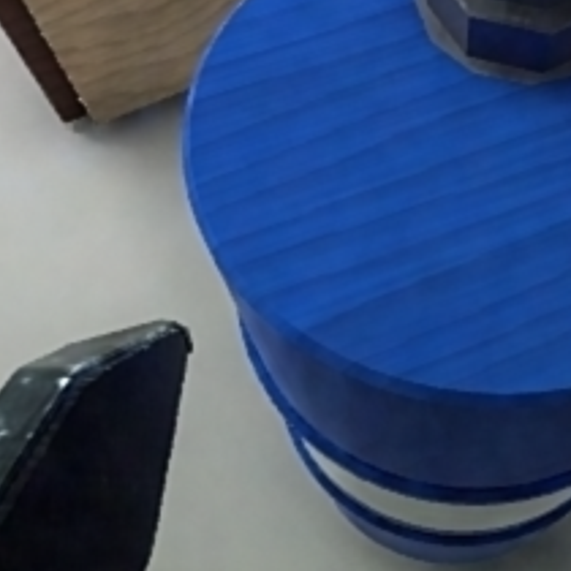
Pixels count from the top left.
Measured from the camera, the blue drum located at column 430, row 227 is 0.065 meters away.
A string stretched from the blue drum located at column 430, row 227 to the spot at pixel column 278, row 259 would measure 0.014 meters.
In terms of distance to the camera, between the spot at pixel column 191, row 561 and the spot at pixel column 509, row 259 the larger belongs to the spot at pixel column 191, row 561.
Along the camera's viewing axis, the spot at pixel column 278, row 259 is 0.066 meters out.
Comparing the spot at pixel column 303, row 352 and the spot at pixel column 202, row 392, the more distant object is the spot at pixel column 202, row 392.
